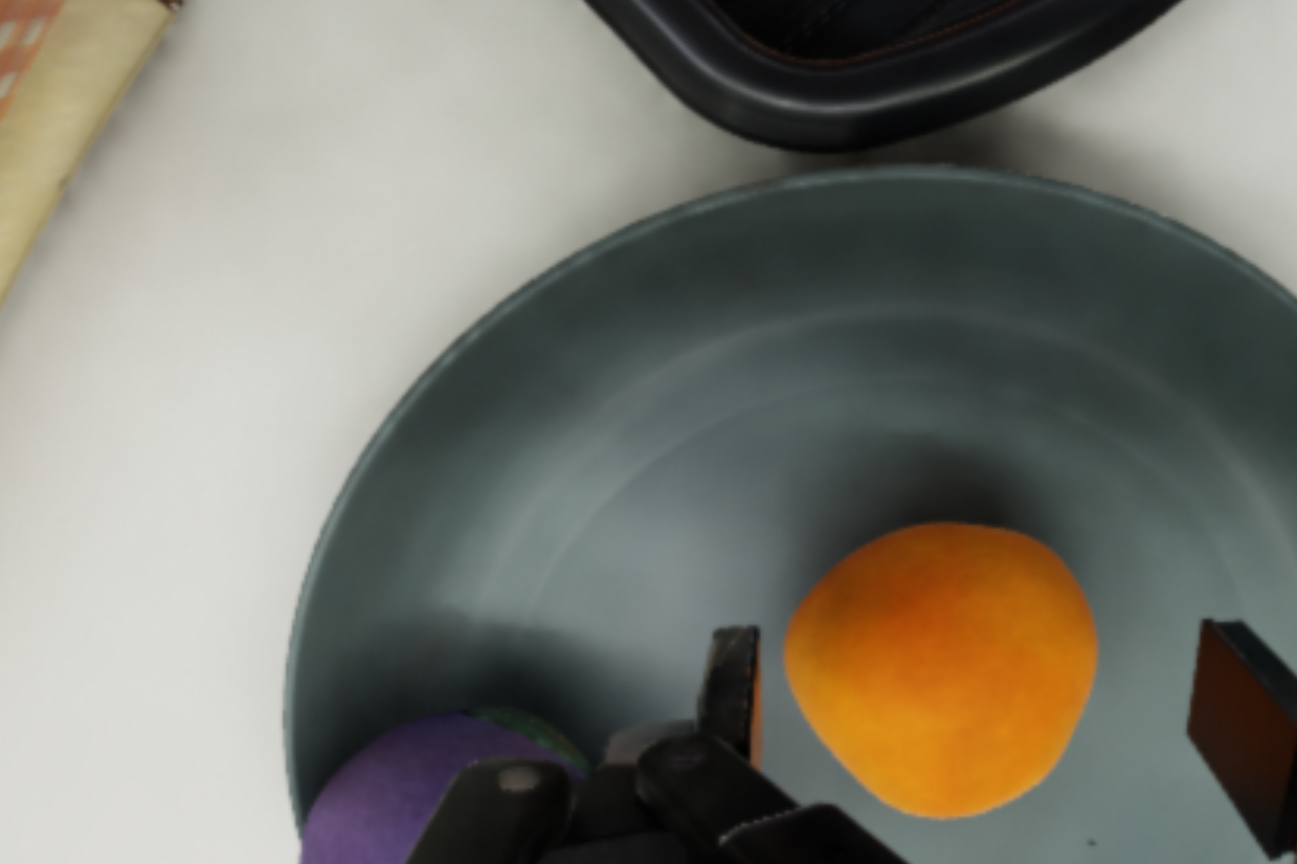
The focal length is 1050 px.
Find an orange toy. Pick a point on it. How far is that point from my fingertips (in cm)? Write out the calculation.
Where the fingertips would meet: at (976, 660), depth ≈ 17.1 cm
Orange toy: at (987, 636), depth ≈ 17.0 cm
Ahead = object depth − fingertip depth = 17.0 − 17.1 = -0.1 cm
Right of the fingertips ≈ 0.2 cm
Down from the fingertips ≈ -0.4 cm
Distance = √(ahead² + right² + down²) = √((-0.1)² + 0.2² + (-0.4)²) = 0.5 cm
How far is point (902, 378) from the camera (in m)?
0.202
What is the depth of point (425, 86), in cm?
19.2
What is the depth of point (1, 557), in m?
0.220
